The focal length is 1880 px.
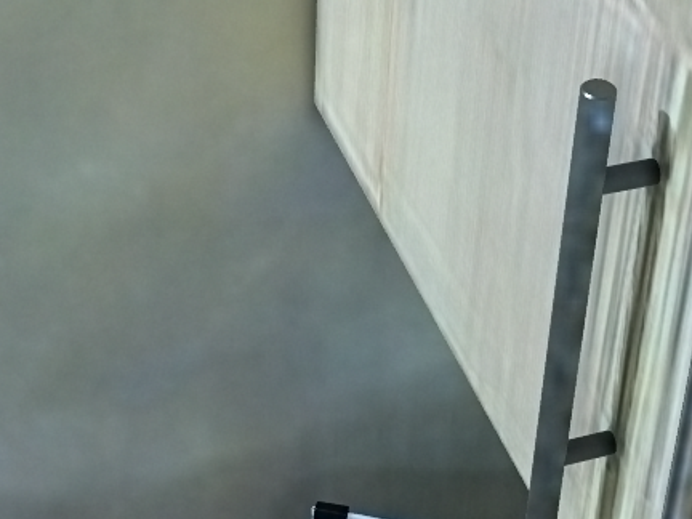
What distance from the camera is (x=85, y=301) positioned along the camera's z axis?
1.066 metres

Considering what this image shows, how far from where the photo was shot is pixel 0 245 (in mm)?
1022

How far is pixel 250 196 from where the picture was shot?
105.7 centimetres

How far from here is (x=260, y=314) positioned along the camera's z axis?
1.116 m

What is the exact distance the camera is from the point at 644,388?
2.210 ft

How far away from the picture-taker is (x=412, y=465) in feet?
4.087

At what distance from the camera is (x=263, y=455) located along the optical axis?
1.193 metres

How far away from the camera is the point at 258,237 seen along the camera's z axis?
42.44 inches

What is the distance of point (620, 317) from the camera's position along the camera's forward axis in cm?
68.2
